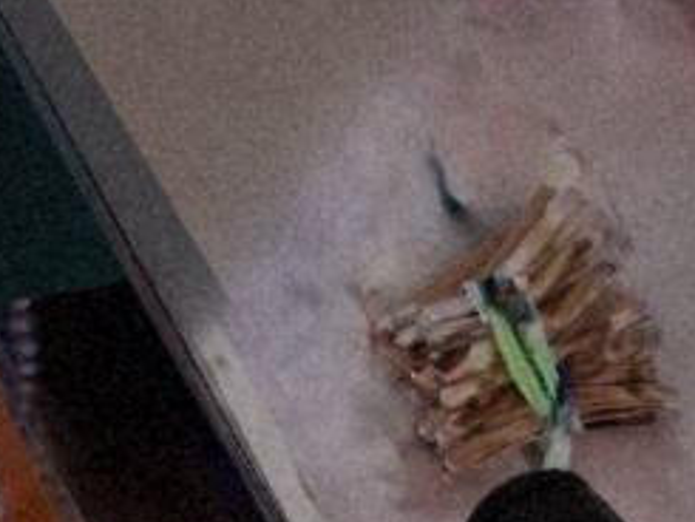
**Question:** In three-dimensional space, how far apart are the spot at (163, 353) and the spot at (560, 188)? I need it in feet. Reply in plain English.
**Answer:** The vector from the spot at (163, 353) to the spot at (560, 188) has a length of 1.2 feet.

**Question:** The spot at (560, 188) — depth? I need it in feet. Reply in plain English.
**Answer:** The distance from the camera to the spot at (560, 188) comes out to 6.1 feet.

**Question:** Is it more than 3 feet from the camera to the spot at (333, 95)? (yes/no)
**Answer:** Yes.

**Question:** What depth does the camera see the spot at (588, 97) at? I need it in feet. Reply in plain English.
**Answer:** The distance between the lens and the spot at (588, 97) is 6.4 feet.

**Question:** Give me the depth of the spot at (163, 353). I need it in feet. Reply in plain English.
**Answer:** From the lens, the spot at (163, 353) is about 6.3 feet away.

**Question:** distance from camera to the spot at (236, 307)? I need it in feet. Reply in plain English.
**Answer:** From the lens, the spot at (236, 307) is about 5.6 feet away.

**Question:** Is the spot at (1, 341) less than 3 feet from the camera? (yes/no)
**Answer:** No.

